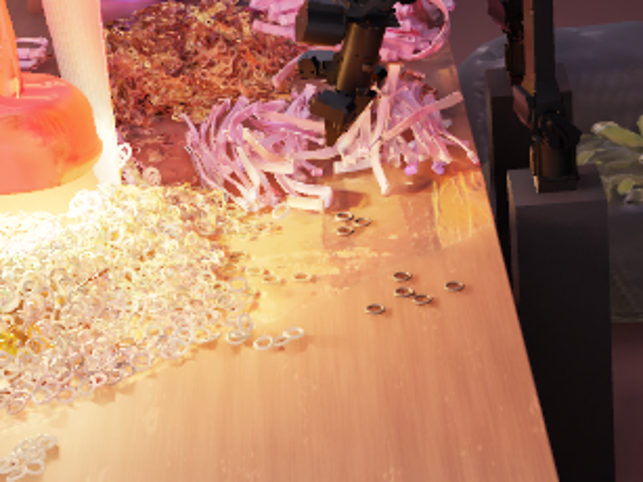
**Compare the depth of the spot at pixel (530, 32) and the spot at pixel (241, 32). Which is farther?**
The spot at pixel (241, 32)

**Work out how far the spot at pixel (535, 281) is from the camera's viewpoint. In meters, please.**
3.36 m

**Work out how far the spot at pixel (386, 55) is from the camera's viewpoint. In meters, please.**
3.89 m

